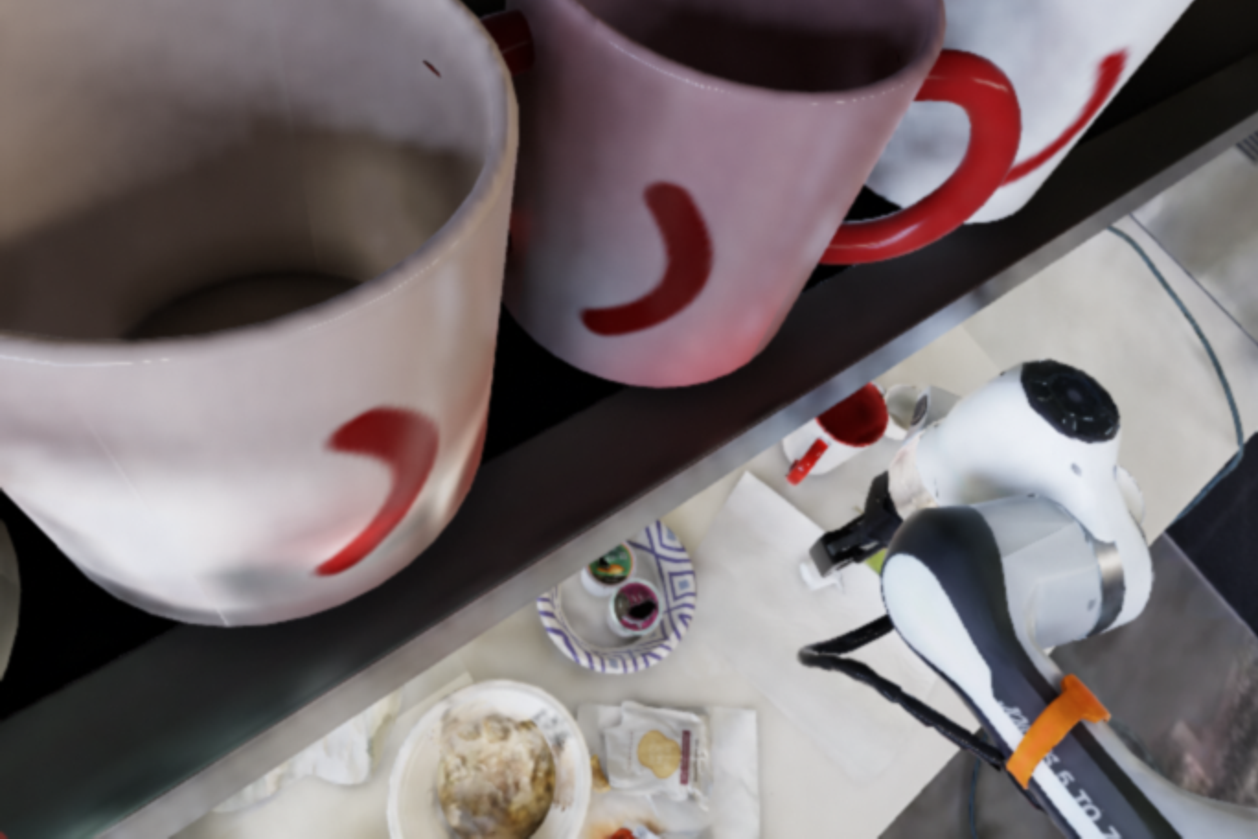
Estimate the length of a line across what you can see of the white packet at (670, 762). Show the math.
Actual size ≈ 9.8 cm
Edge pixels: (607, 751), (713, 771)
Size in the image = √((713 − 607)² + (771 − 751)²) = 108 px
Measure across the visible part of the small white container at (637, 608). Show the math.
Actual size ≈ 5.1 cm
Edge pixels: (634, 577), (634, 636)
Size in the image = 636 − 577 = 59 px
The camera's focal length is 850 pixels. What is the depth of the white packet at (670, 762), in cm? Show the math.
Distance from the camera = focal length × actual size ÷ size in the image = 850 × 9.8 ÷ 108 = 77.1 cm
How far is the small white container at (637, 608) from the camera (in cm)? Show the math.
Distance from the camera = focal length × actual size ÷ size in the image = 850 × 5.1 ÷ 59 = 73.5 cm
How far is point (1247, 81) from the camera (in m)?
0.379
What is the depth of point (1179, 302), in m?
1.283
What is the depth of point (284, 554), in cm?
13.1
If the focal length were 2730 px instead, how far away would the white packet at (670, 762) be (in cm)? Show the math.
Distance from the camera = focal length × actual size ÷ size in the image = 2730 × 9.8 ÷ 108 = 247.7 cm
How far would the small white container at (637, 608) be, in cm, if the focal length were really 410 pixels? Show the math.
Distance from the camera = focal length × actual size ÷ size in the image = 410 × 5.1 ÷ 59 = 35.4 cm
